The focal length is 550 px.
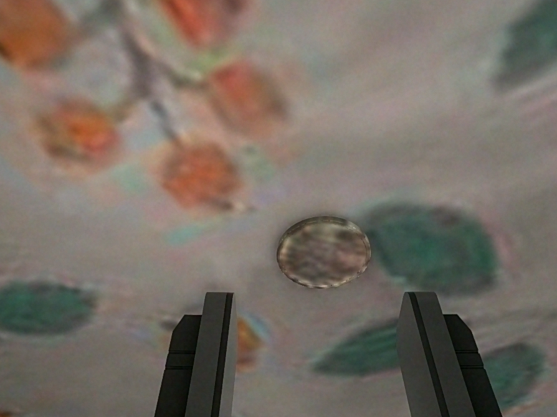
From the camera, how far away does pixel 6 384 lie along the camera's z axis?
0.188 meters

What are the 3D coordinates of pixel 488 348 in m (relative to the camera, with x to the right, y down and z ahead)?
(0.066, 0.044, 0.173)

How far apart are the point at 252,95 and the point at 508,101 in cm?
5.6

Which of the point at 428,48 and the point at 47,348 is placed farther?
the point at 47,348

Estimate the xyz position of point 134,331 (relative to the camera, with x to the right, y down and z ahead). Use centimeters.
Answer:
(-4.4, 3.8, 16.9)

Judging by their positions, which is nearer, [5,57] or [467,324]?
[5,57]

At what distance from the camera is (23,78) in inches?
4.61

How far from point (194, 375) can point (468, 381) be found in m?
0.058

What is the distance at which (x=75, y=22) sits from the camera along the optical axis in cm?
10.9

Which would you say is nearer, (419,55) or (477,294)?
(419,55)

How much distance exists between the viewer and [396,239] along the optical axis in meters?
0.145

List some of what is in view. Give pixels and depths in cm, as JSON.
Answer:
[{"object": "coin", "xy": [310, 240], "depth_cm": 14.2}]

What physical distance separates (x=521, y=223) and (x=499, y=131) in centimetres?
3.0

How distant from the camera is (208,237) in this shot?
0.145 meters

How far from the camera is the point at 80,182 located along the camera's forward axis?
0.134m

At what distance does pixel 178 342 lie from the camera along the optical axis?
0.410 feet

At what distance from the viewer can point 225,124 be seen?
12.4 centimetres
